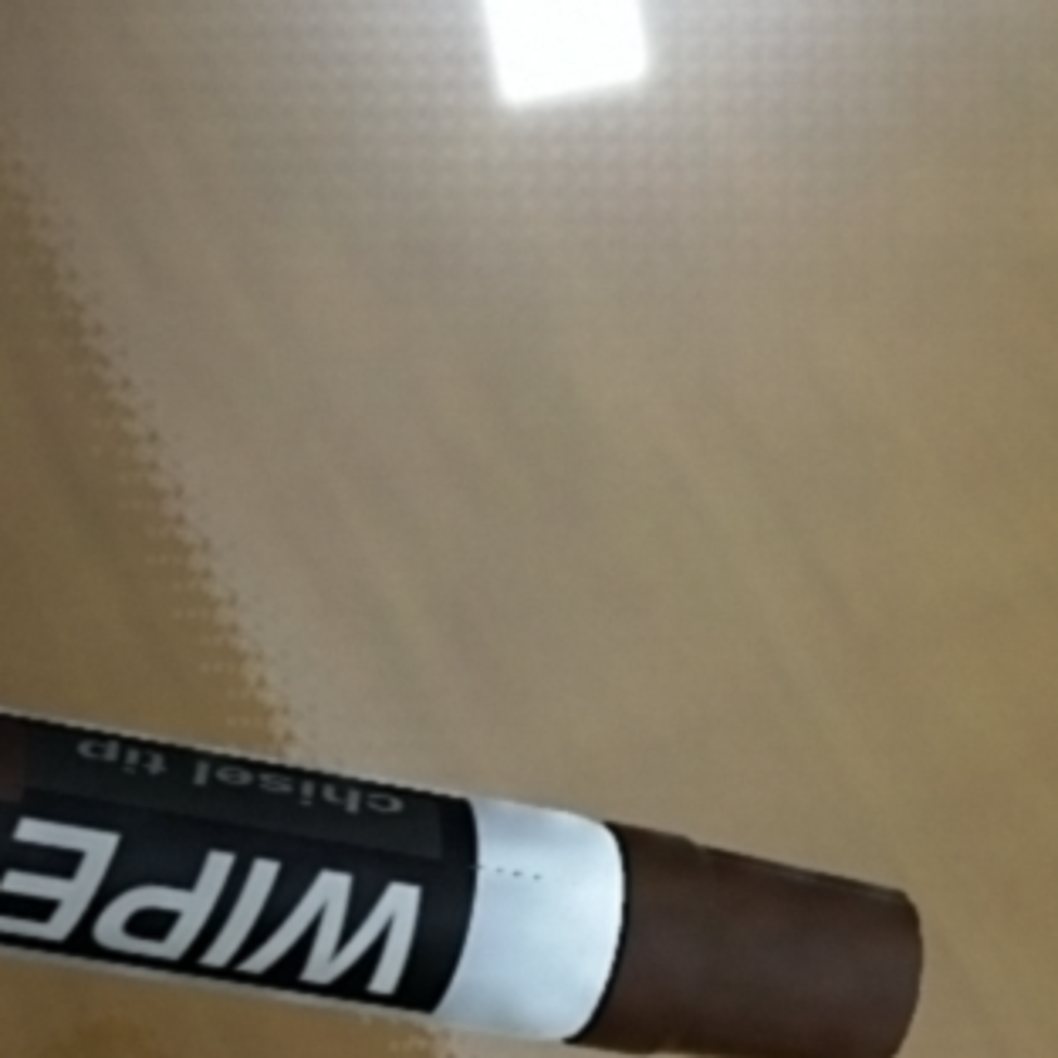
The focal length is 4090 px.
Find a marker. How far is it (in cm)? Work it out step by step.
Position in the image: (464, 890)
Edges: (258, 996), (301, 764)
Span in the image = sqrt((301 - 258)^2 + (996 - 764)^2) = 236 px
Real span ≈ 1.8 cm
Depth = focal length * real span / span in the image = 4090 * 1.8 / 236 = 31.2 cm
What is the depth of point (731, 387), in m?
0.572
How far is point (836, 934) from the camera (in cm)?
33.5
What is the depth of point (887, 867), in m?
0.533
